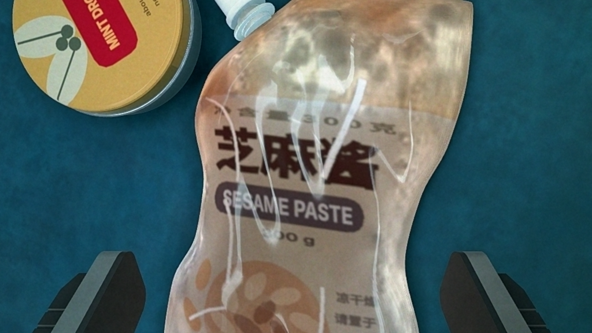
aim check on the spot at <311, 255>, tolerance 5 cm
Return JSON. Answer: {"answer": true}
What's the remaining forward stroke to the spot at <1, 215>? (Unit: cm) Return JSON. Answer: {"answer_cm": 6.6}
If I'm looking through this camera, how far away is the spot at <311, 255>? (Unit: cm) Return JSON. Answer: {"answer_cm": 13.8}
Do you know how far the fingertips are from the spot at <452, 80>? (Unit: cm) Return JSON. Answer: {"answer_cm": 9.1}
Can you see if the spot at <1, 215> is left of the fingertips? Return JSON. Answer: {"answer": true}
